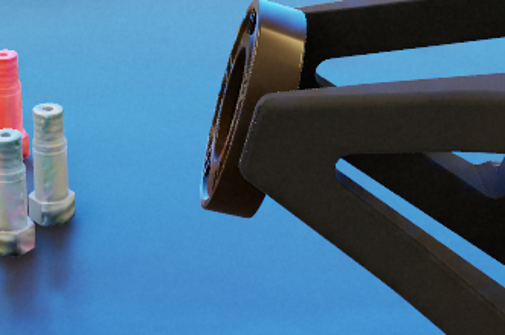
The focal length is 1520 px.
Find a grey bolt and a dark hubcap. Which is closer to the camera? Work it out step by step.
Grey bolt: at (12, 212), depth ~ 64.2 cm
Dark hubcap: at (254, 73), depth ~ 25.2 cm
Comparison: 25.2 < 64.2
Closer to the camera: dark hubcap
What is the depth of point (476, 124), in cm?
24.1
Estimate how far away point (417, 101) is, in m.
0.242
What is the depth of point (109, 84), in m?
0.828
